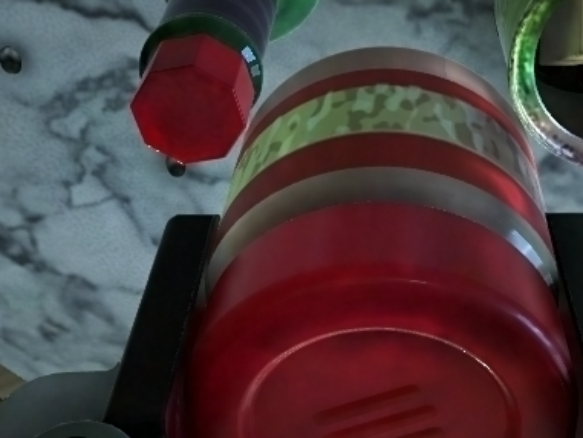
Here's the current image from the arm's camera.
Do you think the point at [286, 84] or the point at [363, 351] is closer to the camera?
the point at [363, 351]
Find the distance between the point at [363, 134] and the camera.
0.11 meters
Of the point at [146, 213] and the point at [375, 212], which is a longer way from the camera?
the point at [146, 213]
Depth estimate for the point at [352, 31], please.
0.37 meters
